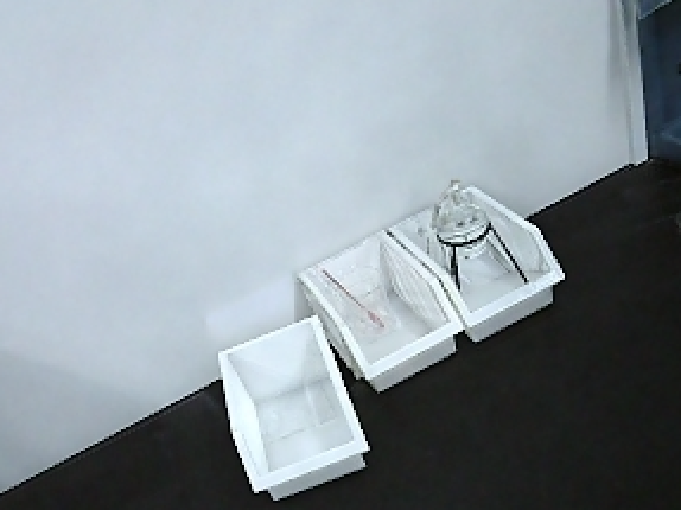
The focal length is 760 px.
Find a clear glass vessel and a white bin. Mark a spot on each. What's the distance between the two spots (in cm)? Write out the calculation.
Clear glass vessel: at (466, 228), depth ≈ 109.0 cm
White bin: at (314, 440), depth ≈ 108.7 cm
Gap in the image plane ≈ 37.3 cm
Depth gap = 109.0 − 108.7 = 0.3 cm
Total distance = √(gap in the image plane² + depth gap²) = √(37.3² + 0.3²) = 37.3 cm
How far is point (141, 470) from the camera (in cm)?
117.1
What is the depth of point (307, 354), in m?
1.147
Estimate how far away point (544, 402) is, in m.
1.000
